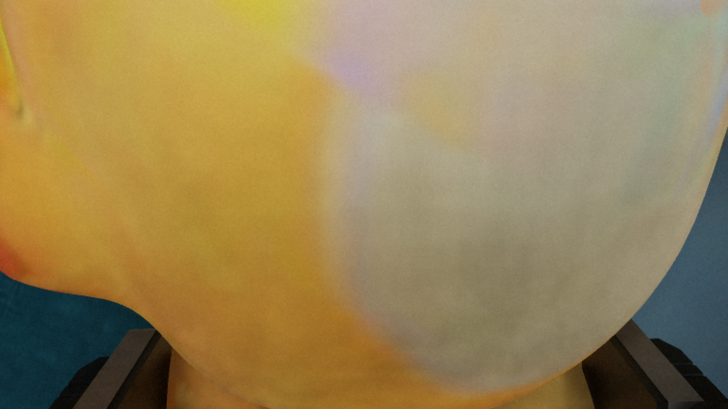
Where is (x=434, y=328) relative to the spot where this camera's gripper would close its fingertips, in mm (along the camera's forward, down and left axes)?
(-50, -15, -6)

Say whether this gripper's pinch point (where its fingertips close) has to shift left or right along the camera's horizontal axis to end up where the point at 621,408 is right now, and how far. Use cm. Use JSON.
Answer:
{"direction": "right", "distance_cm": 3.8}

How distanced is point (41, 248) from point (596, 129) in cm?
7.8

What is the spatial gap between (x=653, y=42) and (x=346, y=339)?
0.168 ft

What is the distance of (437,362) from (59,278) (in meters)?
0.058

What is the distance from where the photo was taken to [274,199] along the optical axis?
0.300 feet

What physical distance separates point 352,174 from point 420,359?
0.097ft

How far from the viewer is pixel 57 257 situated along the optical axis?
114mm

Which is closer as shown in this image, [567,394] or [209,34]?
[209,34]

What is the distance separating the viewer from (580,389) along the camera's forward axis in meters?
0.140

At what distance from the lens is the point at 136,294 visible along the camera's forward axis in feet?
0.377

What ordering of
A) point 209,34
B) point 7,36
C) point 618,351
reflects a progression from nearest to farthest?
point 209,34 < point 7,36 < point 618,351

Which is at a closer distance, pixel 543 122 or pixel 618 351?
pixel 543 122

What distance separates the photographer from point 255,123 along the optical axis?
0.086 m

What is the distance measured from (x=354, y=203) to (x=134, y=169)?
1.14 inches

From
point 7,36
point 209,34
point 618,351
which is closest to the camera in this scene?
point 209,34

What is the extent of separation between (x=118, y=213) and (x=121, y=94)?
20mm

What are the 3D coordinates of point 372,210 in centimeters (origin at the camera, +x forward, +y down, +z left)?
(9.0, 0.1, -0.1)

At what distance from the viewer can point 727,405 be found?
0.337 feet

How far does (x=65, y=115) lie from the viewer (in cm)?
10.1

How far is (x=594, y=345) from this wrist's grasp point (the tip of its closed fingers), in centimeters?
4.6

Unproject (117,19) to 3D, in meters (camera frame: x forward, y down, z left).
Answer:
(0.086, -0.020, 0.027)

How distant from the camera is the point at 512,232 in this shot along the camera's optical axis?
9.4 centimetres

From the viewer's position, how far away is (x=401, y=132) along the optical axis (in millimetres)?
85

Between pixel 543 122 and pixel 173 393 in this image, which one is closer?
pixel 543 122

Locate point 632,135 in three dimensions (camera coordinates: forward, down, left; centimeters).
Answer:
(9.3, -0.8, -3.2)
